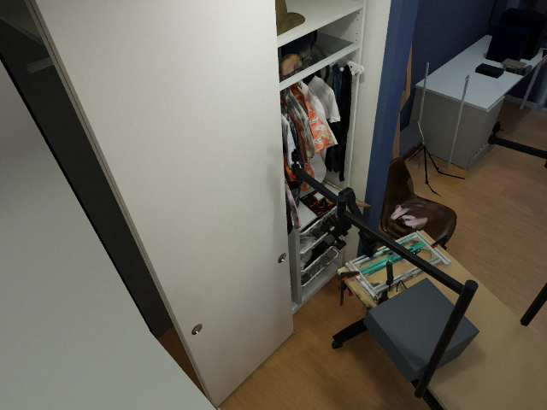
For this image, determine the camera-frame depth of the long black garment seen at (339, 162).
2.48 meters
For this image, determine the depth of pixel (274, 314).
2.54 meters
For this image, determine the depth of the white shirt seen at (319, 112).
2.15 meters
